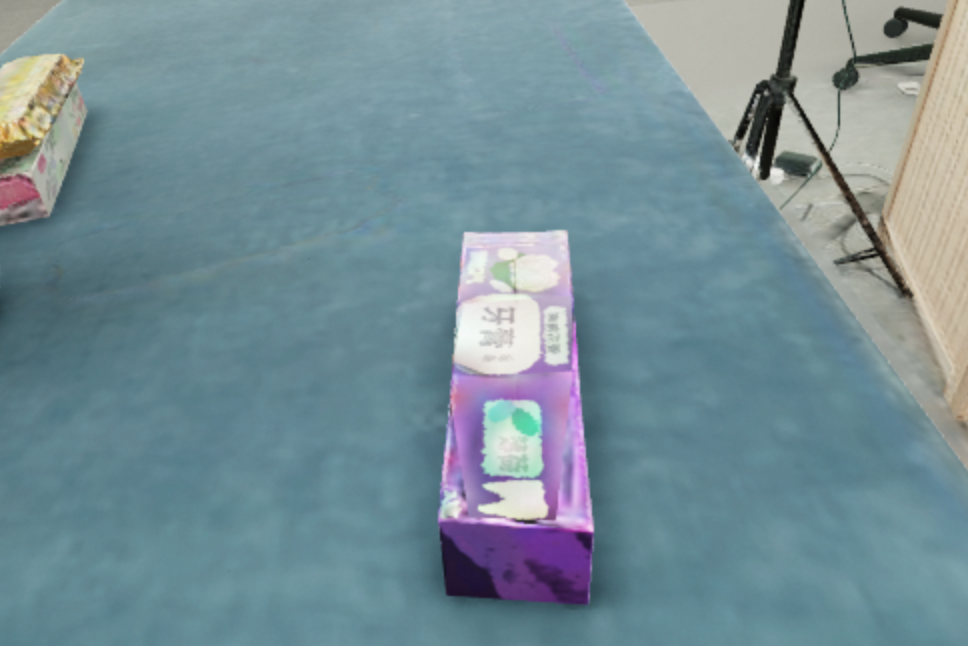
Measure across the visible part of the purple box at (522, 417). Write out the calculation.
True span ≈ 5.2 cm
Endpoints: (448, 417), (582, 417)
Span in pixels = 582 - 448 = 134 px
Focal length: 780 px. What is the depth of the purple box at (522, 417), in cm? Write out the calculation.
Distance from the camera = focal length * true span / span in pixels = 780 * 5.2 / 134 = 30.3 cm
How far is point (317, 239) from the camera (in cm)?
51.0
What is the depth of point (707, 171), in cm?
52.1
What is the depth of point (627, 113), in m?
0.602
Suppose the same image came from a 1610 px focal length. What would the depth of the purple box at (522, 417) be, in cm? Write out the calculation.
Distance from the camera = focal length * true span / span in pixels = 1610 * 5.2 / 134 = 62.5 cm
